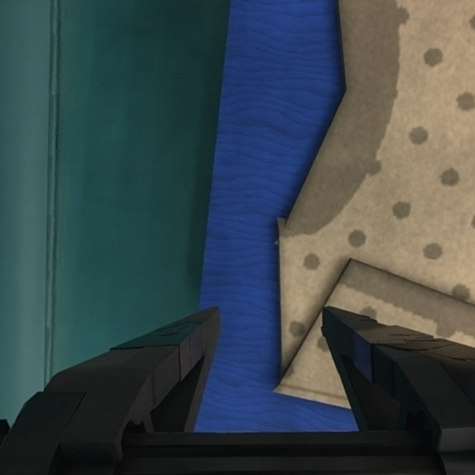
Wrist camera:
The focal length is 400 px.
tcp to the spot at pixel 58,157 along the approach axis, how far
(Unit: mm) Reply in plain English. The approach-axis offset between the TCP and the spot at pixel 58,157 is 192 mm.
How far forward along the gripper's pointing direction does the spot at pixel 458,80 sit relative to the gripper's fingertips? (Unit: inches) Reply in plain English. Projected onto the approach axis, the distance from the fingertips to the spot at pixel 458,80 comes to 2.7 in.
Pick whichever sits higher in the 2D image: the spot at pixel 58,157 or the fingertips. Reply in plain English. In the 2D image, the spot at pixel 58,157 appears higher than the fingertips.
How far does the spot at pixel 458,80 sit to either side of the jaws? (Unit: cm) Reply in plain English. The side offset from the fingertips to the spot at pixel 458,80 works out to 8.5 cm to the right.
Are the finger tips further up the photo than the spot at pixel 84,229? No.
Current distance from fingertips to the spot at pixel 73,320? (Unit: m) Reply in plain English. Measured at the fingertips, my distance to the spot at pixel 73,320 is 0.242 m.
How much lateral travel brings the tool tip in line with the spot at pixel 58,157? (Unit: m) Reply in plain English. The left/right displacement of the spot at pixel 58,157 relative to the tool tip is 0.178 m to the left.
